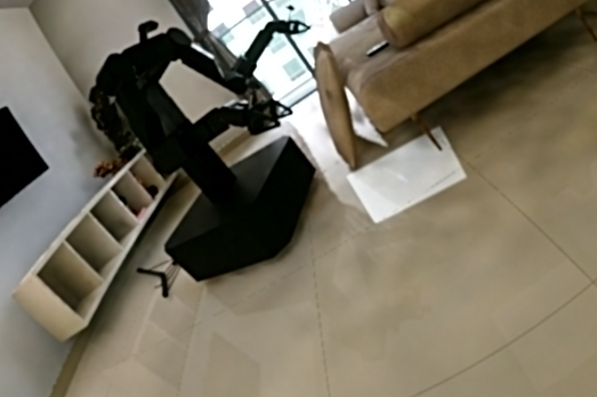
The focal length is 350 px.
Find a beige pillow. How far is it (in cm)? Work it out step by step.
Position in the image: (335, 108)
Opposite edges: (322, 50), (351, 166)
Apparent span = √((351 - 322)² + (166 - 50)²) = 120 px
True span ≈ 50.4 cm
Distance = focal length × true span / apparent span = 350 × 50.4 / 120 = 147.0 cm
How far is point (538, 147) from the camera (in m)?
0.932
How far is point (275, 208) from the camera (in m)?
1.251
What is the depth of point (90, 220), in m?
1.888
